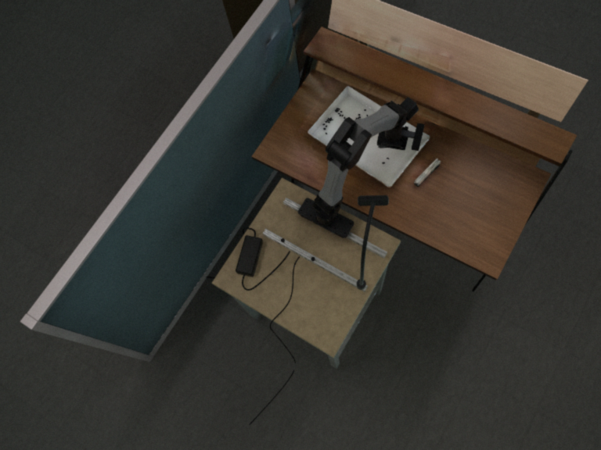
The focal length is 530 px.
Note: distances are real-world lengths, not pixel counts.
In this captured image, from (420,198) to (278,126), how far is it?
61.0 centimetres

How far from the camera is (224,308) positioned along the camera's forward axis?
2611mm

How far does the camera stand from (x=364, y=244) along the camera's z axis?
154.5 cm

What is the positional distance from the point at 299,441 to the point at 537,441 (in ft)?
3.372

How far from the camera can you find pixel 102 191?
2888mm

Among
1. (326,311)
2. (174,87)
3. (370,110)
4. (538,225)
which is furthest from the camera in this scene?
(174,87)

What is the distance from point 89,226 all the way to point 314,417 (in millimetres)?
1518

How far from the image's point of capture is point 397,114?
5.443ft

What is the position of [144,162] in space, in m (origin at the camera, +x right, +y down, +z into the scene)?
(-0.515, -0.208, 1.762)

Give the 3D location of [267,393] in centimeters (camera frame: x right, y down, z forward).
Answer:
(-15.3, 77.7, 246.0)

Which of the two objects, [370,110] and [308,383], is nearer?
[370,110]

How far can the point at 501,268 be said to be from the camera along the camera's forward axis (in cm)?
181.3

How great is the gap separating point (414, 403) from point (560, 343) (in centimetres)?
72.2

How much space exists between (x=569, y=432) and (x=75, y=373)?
2263mm

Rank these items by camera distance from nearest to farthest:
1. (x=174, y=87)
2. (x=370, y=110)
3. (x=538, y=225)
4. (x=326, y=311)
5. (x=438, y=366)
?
(x=326, y=311) → (x=370, y=110) → (x=438, y=366) → (x=538, y=225) → (x=174, y=87)

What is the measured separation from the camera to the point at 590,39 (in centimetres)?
295.0

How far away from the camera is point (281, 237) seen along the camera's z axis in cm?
191.7

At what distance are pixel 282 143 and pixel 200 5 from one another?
5.523ft

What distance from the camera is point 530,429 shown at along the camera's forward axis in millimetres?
2316

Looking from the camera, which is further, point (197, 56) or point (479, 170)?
point (197, 56)

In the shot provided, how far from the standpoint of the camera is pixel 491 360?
7.959 feet

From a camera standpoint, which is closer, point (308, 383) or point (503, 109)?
point (503, 109)

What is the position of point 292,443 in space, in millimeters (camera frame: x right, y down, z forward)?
(-37, 975, 2379)
